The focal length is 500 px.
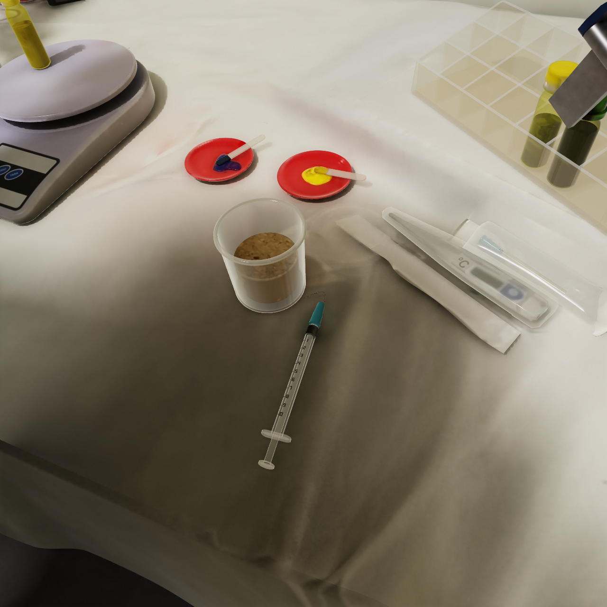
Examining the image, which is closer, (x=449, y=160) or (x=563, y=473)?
(x=563, y=473)

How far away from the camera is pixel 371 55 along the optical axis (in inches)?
20.44

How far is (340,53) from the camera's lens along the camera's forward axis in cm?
54.5

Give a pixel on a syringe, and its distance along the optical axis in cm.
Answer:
(280,424), 27.8 cm

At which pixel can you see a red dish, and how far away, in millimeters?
(293, 176), 419 millimeters

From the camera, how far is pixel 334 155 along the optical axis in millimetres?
426

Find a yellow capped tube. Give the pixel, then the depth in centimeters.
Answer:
(22, 22), 45.3 centimeters

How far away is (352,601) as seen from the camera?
21.8cm

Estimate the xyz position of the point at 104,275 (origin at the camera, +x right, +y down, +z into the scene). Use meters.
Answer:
(-0.146, -0.021, 0.368)

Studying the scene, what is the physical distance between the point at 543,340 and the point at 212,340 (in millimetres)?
207

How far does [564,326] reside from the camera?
313 millimetres

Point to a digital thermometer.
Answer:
[490, 271]

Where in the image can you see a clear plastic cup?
(277, 280)

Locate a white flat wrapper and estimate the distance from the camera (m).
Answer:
[501,335], 0.308 m

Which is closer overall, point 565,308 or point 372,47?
point 565,308

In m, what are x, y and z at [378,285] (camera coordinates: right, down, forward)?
(0.051, -0.012, 0.343)

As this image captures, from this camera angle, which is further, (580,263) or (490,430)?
(580,263)

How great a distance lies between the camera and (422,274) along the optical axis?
1.113ft

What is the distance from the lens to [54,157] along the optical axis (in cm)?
42.6

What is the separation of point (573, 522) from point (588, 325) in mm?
124

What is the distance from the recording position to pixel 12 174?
1.379ft

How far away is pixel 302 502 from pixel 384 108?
32.5 centimetres

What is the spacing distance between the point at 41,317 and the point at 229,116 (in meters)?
0.259
